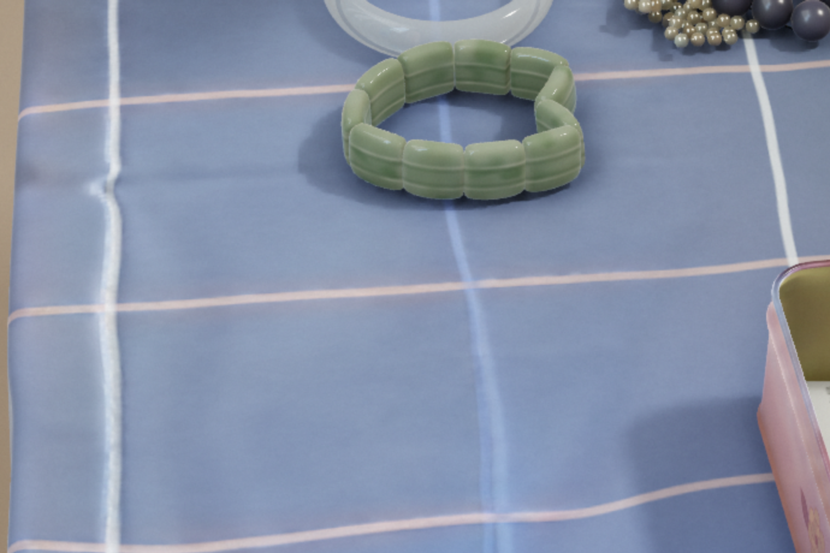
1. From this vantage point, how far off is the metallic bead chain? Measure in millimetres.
Around 1087 mm
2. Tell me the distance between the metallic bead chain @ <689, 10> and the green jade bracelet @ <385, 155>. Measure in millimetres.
Around 127 mm
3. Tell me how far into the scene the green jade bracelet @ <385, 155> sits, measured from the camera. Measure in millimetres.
Around 1022 mm
